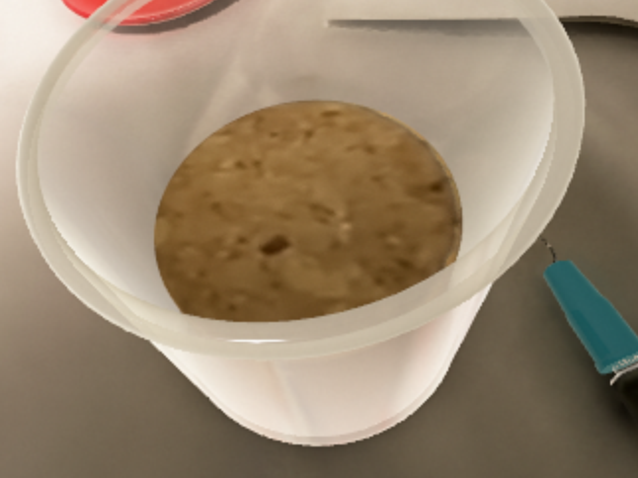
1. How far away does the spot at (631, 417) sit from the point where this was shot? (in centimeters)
The spot at (631, 417) sits about 9.5cm away.
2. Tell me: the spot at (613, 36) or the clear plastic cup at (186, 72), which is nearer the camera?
The clear plastic cup at (186, 72), by the look of it.
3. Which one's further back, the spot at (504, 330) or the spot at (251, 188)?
The spot at (504, 330) is the farther one.
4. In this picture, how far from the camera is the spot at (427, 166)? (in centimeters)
It's about 8.3cm away.
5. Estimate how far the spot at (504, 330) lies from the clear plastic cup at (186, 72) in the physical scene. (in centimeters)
Straight line: 6.7cm.
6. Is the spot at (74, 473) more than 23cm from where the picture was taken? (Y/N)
N
